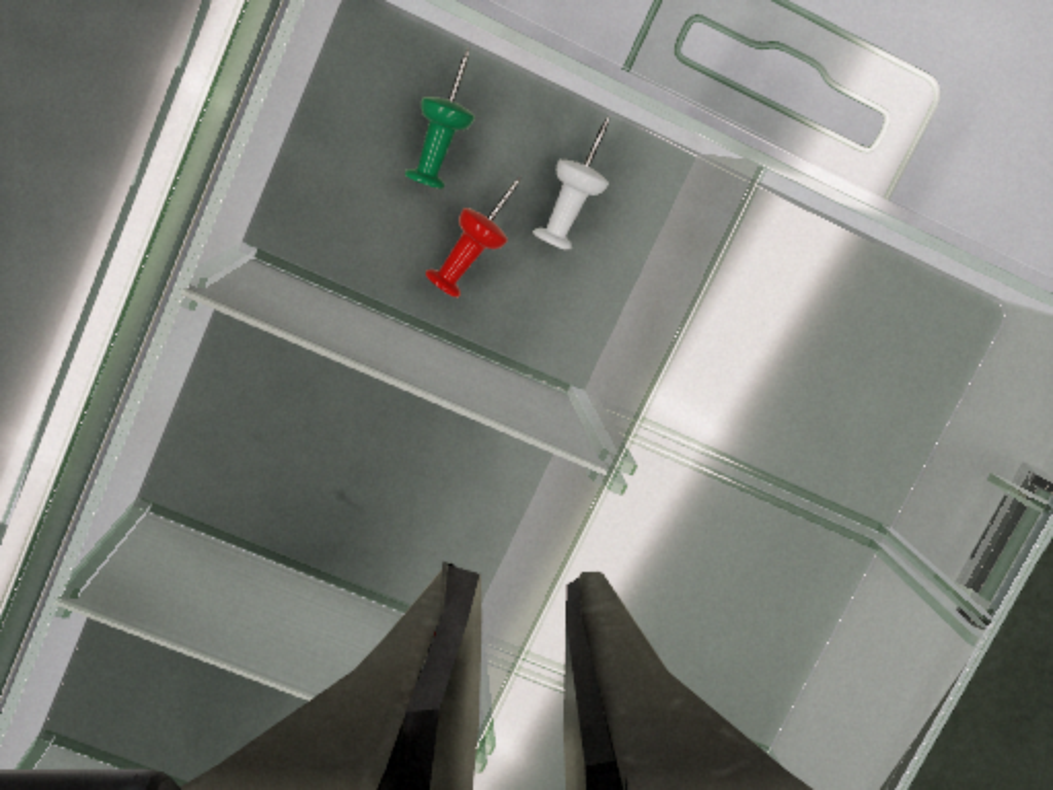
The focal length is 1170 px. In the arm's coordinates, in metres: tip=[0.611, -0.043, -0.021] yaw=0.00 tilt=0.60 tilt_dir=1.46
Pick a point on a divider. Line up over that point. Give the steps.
Divider: pixel (457, 369)
Spot straight below the gripper: (496, 432)
Error right in the image: about -0.007 m
Error up in the image: about 0.014 m
Image right, in the arm's axes = (cos(yaw), sin(yaw)) = (cos(0.00), sin(0.00)) = (1.000, 0.000)
Image up, in the arm's axes = (-sin(yaw), cos(yaw)) = (0.000, 1.000)
Move = error right * image right + error up * image up = -0.007 * (1.000, 0.000) + 0.014 * (0.000, 1.000) = (-0.007, 0.014) m
Goal = tip + move = (0.611, -0.043) + (-0.007, 0.014) = (0.604, -0.029) m
Distance to move = sqrt((-0.007)^2 + 0.014^2) = 0.016 m
Lined up already (within 0.02 m)? 0.016 < 0.02, so yes
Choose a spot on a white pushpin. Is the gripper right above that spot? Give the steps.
White pushpin: pixel (566, 206)
Spot straight below the gripper: (496, 432)
Error right in the image: about 0.010 m
Error up in the image: about 0.039 m
Image right, in the arm's axes = (cos(yaw), sin(yaw)) = (cos(0.00), sin(0.00)) = (1.000, 0.000)
Image up, in the arm's axes = (-sin(yaw), cos(yaw)) = (0.000, 1.000)
Move = error right * image right + error up * image up = 0.010 * (1.000, 0.000) + 0.039 * (0.000, 1.000) = (0.010, 0.039) m
Goal = tip + move = (0.611, -0.043) + (0.010, 0.039) = (0.621, -0.004) m
Distance to move = sqrt(0.010^2 + 0.039^2) = 0.040 m
Lined up (within 0.02 m)? 0.040 >= 0.02, so no
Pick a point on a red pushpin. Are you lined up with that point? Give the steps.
Red pushpin: pixel (474, 229)
Spot straight below the gripper: (496, 432)
Error right in the image: about -0.005 m
Error up in the image: about 0.035 m
Image right, in the arm's axes = (cos(yaw), sin(yaw)) = (cos(0.00), sin(0.00)) = (1.000, 0.000)
Image up, in the arm's axes = (-sin(yaw), cos(yaw)) = (0.000, 1.000)
Move = error right * image right + error up * image up = -0.005 * (1.000, 0.000) + 0.035 * (0.000, 1.000) = (-0.005, 0.035) m
Goal = tip + move = (0.611, -0.043) + (-0.005, 0.035) = (0.606, -0.008) m
Distance to move = sqrt((-0.005)^2 + 0.035^2) = 0.035 m
Lined up (within 0.02 m)? 0.035 >= 0.02, so no
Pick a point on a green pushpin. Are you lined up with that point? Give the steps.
Green pushpin: pixel (447, 116)
Spot straight below the gripper: (496, 432)
Error right in the image: about -0.009 m
Error up in the image: about 0.053 m
Image right, in the arm's axes = (cos(yaw), sin(yaw)) = (cos(0.00), sin(0.00)) = (1.000, 0.000)
Image up, in the arm's axes = (-sin(yaw), cos(yaw)) = (0.000, 1.000)
Move = error right * image right + error up * image up = -0.009 * (1.000, 0.000) + 0.053 * (0.000, 1.000) = (-0.009, 0.053) m
Goal = tip + move = (0.611, -0.043) + (-0.009, 0.053) = (0.602, 0.010) m
Distance to move = sqrt((-0.009)^2 + 0.053^2) = 0.054 m
Lined up (within 0.02 m)? 0.054 >= 0.02, so no
